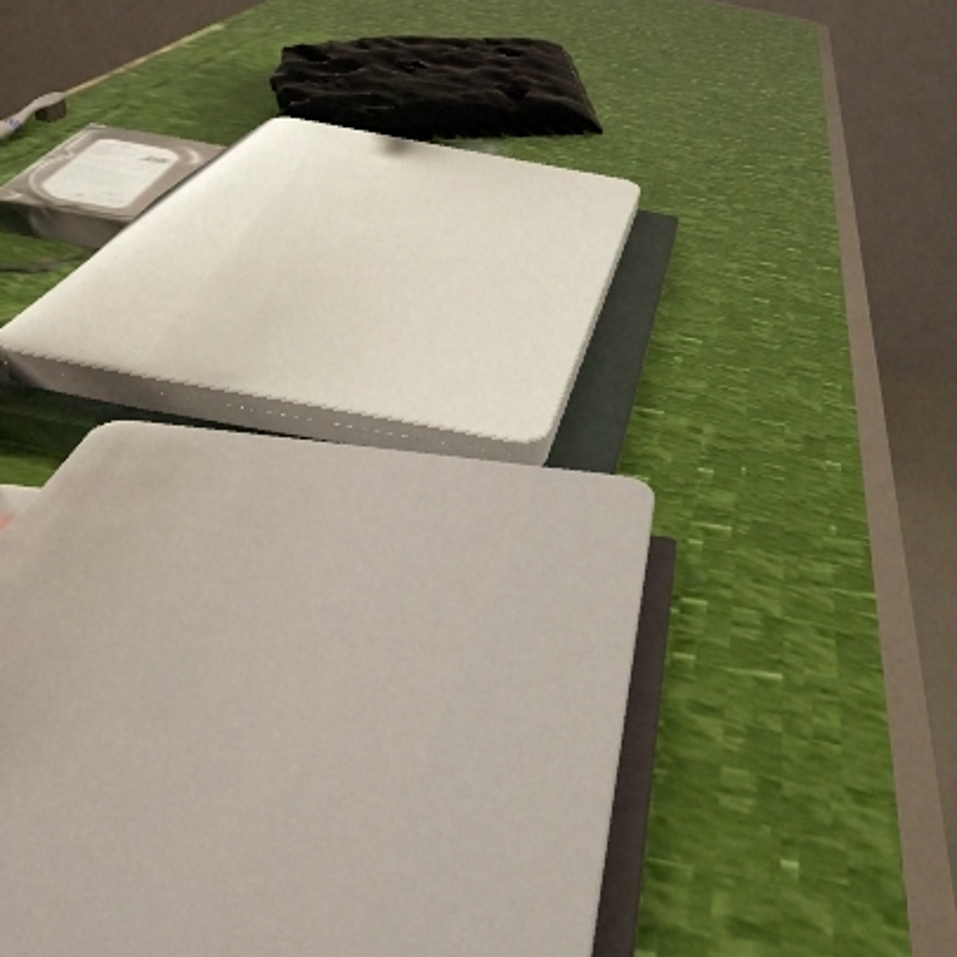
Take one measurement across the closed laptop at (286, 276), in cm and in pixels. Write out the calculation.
Real size ≈ 24.6 cm
Edges: (109, 243), (592, 333)
Size in pixels = √((592 - 109)² + (333 - 243)²) = 491 px
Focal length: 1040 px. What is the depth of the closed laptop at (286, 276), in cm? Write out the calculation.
Distance from the camera = focal length · real size / size in pixels = 1040 · 24.6 / 491 = 52.1 cm
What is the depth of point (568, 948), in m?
0.26
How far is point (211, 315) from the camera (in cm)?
47.9
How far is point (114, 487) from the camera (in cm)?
37.4
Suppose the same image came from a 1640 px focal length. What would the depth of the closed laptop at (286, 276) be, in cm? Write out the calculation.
Distance from the camera = focal length · real size / size in pixels = 1640 · 24.6 / 491 = 82.2 cm
